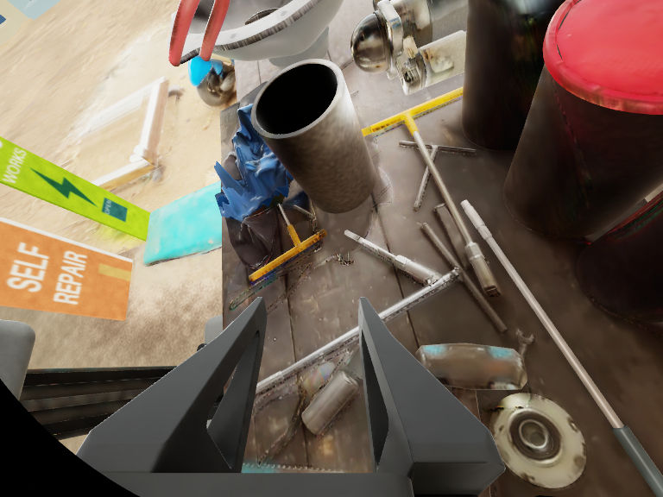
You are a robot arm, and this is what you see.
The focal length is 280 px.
**Question:** The hollow metal cylinder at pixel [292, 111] closer than 14 cm to the fingertips?
**Answer:** no

**Question:** Teleop check — nudging the hand 3 cm forward, would it still be short of the spot at pixel [650, 60]?
**Answer:** yes

**Question:** Estimate the left/right move needed to align the gripper with the spot at pixel [650, 60]. (Unit: cm) Roughly is fine. Positive means right.
**Answer:** 16

**Question:** Estimate the left/right move needed to align the gripper with the spot at pixel [445, 28]. (Unit: cm) Roughly is fine. Use signs: + is right.
**Answer:** 15

**Question:** You're trying to reach the spot at pixel [389, 32]. Move left or right?
**Answer:** right

**Question:** How far should I advance the hand so its fingertips are level with the spot at pixel [445, 28] (cm)? Roughly is fine.
**Answer:** 35

